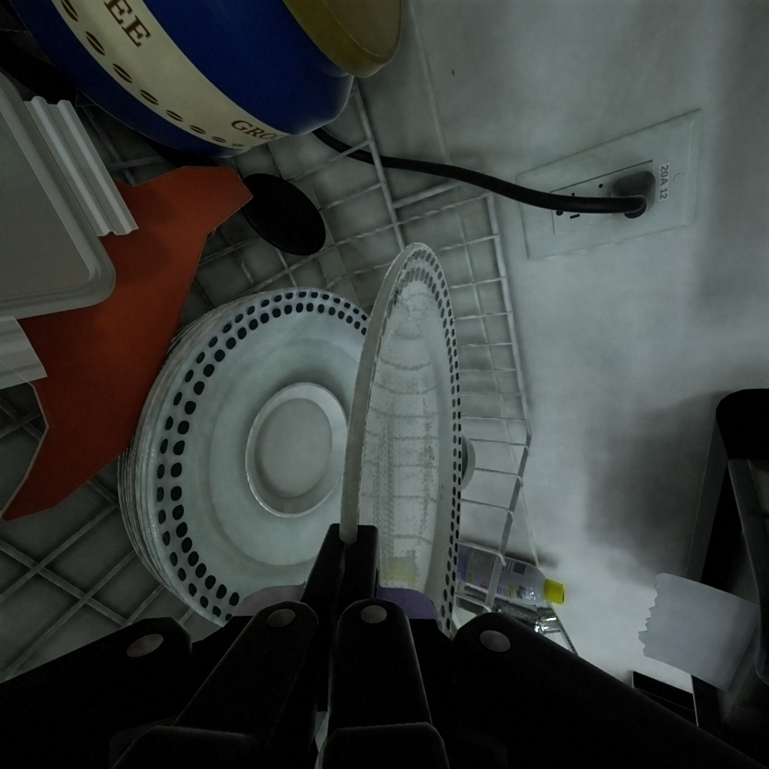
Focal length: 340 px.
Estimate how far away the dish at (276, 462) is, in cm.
25.8
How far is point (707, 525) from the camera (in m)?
0.337
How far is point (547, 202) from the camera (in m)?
0.221
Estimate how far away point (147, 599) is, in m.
0.231
